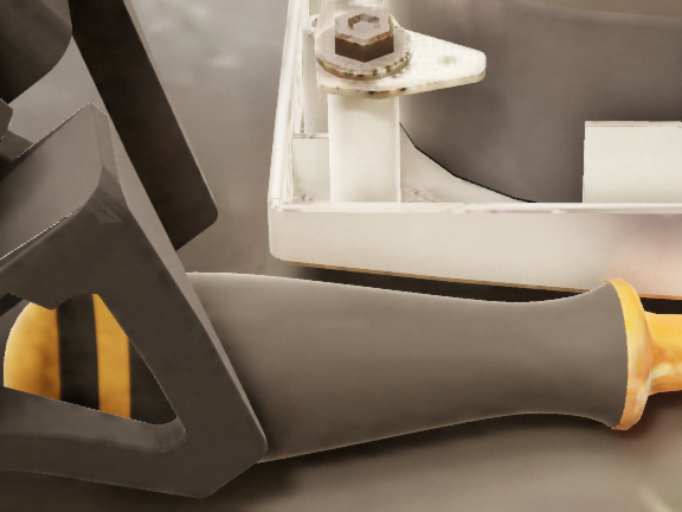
In this picture, how far from the camera is pixel (190, 102)?
About 57.5 cm from the camera.
How long would a straight line from pixel (96, 157) to pixel (346, 409) be?
Roughly 9.0 cm in a straight line.
How much more distant from the viewpoint is pixel (377, 58) than pixel (96, 157)?
Depth difference is 8.4 cm.
Pixel (346, 409) and pixel (49, 290): which is further from the camera?
Pixel (346, 409) is the farther one.
depth from camera for pixel (373, 494)
The camera is 49.6 cm from pixel (373, 494).
How far from the camera would you say pixel (58, 245) is?
Maybe 41.1 cm.
